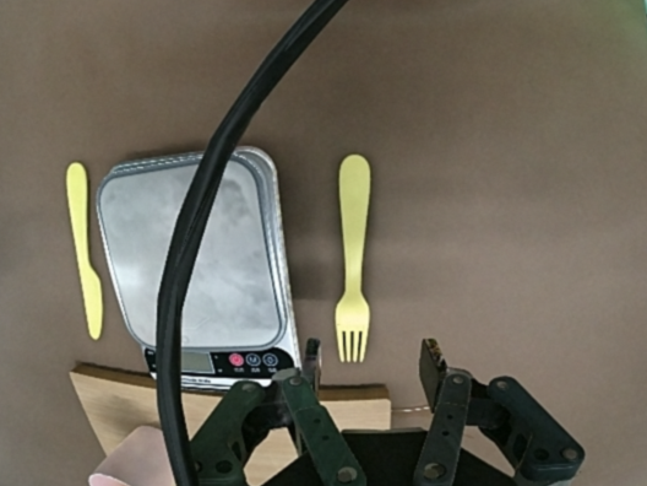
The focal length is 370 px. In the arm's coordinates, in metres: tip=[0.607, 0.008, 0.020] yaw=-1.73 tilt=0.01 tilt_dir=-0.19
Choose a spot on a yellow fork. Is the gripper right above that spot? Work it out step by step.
Yellow fork: at (346, 319)
Spot straight below the gripper: (361, 285)
Error right in the image ≈ -0.013 m
Error up in the image ≈ -0.028 m
Image right, in the arm's axes = (cos(yaw), sin(yaw)) = (cos(-1.73), sin(-1.73)) = (-0.159, -0.987)
Image up, in the arm's axes = (-sin(yaw), cos(yaw)) = (0.987, -0.159)
Move = error right × image right + error up × image up = -0.013 × (-0.159, -0.987) + (-0.028) × (0.987, -0.159) = (-0.026, 0.017) m
Target = tip + move = (0.607, 0.008) + (-0.026, 0.017) = (0.581, 0.025) m
Length of the move = √((-0.026)² + 0.017²) = 0.031 m
Lined up (within 0.02 m)? 0.031 ≥ 0.02, so no
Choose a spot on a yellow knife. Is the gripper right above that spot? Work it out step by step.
Yellow knife: at (79, 221)
Spot straight below the gripper: (361, 285)
Error right in the image ≈ -0.251 m
Error up in the image ≈ 0.048 m
Image right, in the arm's axes = (cos(yaw), sin(yaw)) = (cos(-1.73), sin(-1.73)) = (-0.159, -0.987)
Image up, in the arm's axes = (-sin(yaw), cos(yaw)) = (0.987, -0.159)
Move = error right × image right + error up × image up = -0.251 × (-0.159, -0.987) + 0.048 × (0.987, -0.159) = (0.087, 0.240) m
Target = tip + move = (0.607, 0.008) + (0.087, 0.240) = (0.694, 0.248) m
Length of the move = √(0.087² + 0.240²) = 0.255 m
Lined up (within 0.02 m)? 0.255 ≥ 0.02, so no
